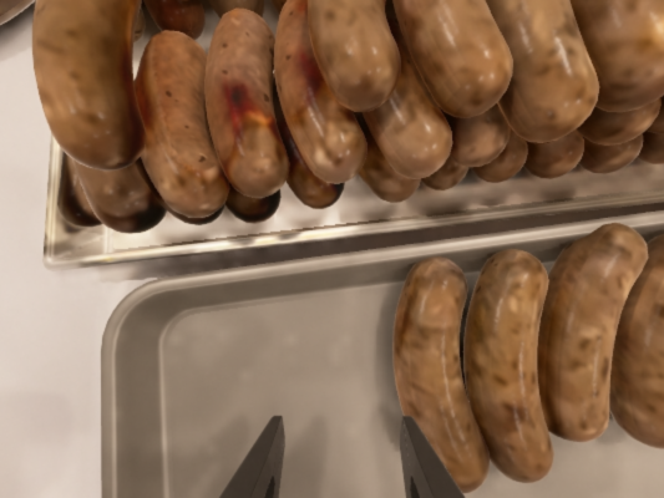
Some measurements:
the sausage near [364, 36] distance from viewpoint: 10 cm
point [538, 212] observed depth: 14 cm
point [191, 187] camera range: 13 cm
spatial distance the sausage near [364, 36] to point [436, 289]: 11 cm
